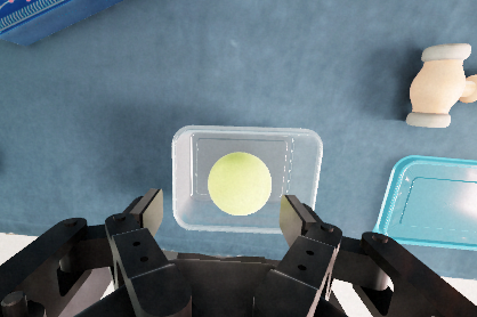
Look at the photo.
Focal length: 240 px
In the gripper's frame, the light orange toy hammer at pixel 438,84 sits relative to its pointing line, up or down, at 7.9 centimetres up.
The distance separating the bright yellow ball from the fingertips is 6.7 centimetres.
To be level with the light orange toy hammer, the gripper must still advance 9.4 centimetres.
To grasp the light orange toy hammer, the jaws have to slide right.
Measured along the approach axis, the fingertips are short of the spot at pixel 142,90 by 12.8 centimetres.
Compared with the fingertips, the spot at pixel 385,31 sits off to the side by 16.2 centimetres right.
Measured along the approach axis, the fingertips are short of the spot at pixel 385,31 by 12.9 centimetres.
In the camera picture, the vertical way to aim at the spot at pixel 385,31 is up.
